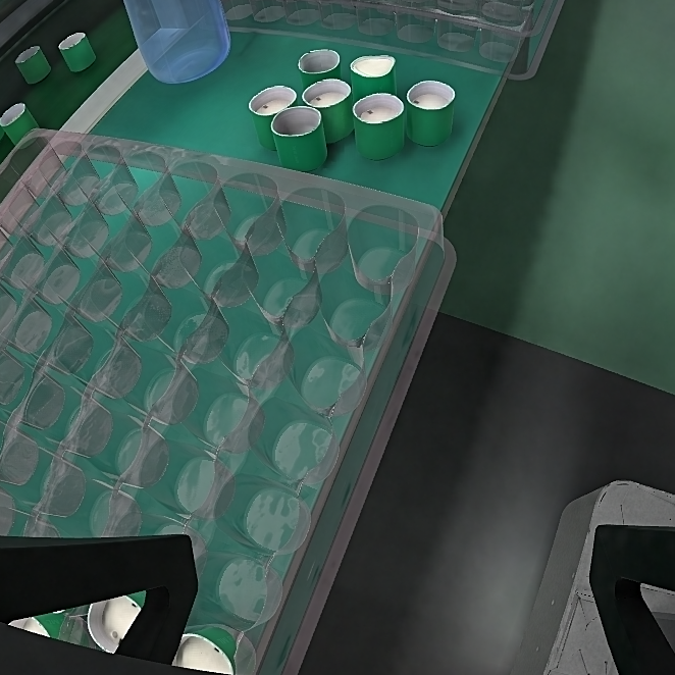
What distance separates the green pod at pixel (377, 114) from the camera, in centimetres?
30.6
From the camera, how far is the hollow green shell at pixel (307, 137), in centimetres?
29.3
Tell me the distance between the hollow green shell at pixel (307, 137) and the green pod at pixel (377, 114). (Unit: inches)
1.9
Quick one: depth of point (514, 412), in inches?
38.7
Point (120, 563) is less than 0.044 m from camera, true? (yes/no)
no
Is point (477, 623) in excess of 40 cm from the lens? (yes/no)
yes
